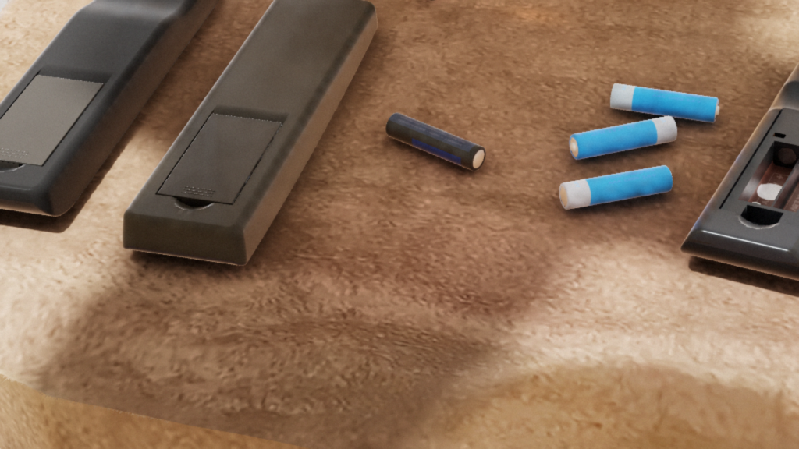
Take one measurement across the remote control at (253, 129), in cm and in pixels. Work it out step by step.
True size ≈ 5.0 cm
Opposite edges: (204, 98), (306, 162)
Apparent size = √((306 − 204)² + (162 − 98)²) = 120 px
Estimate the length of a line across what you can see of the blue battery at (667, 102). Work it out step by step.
True size ≈ 4.4 cm
Opposite edges: (611, 95), (719, 110)
Apparent size = √((719 − 611)² + (110 − 95)²) = 109 px
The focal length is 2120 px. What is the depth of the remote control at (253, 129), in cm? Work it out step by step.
Depth = focal length × true size ÷ apparent size = 2120 × 5.0 ÷ 120 = 88.3 cm
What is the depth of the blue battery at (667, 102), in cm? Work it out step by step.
Depth = focal length × true size ÷ apparent size = 2120 × 4.4 ÷ 109 = 85.6 cm
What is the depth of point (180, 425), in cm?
70.9
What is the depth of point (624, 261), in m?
0.783
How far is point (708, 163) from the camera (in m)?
0.841
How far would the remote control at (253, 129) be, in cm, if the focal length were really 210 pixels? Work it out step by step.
Depth = focal length × true size ÷ apparent size = 210 × 5.0 ÷ 120 = 8.8 cm
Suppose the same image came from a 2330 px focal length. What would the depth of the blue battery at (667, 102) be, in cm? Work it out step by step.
Depth = focal length × true size ÷ apparent size = 2330 × 4.4 ÷ 109 = 94.1 cm
